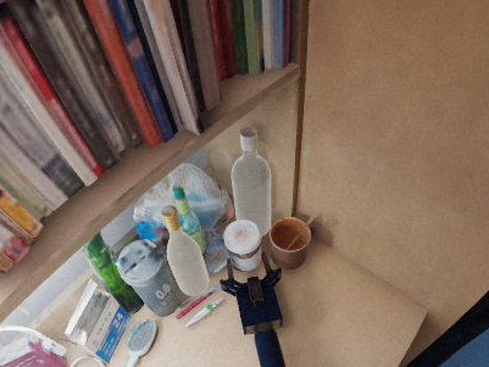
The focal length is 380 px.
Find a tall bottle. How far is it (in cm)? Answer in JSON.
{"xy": [181, 243], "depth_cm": 72.1}
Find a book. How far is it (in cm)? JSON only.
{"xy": [77, 17], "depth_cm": 30.0}
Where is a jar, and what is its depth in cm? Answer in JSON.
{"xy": [237, 260], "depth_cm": 84.9}
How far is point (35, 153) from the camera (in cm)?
35.4
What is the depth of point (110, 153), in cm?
43.8
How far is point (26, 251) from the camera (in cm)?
38.1
